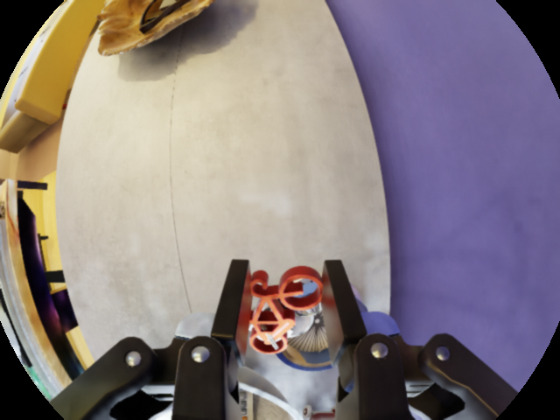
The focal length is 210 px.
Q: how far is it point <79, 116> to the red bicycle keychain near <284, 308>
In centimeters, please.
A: 36.4 centimeters
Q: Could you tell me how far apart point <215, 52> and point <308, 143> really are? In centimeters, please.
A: 16.7 centimeters
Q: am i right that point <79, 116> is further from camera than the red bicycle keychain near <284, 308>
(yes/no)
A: Yes
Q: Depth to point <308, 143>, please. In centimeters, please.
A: 20.0 centimeters
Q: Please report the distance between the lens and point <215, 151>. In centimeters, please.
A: 19.4 centimeters
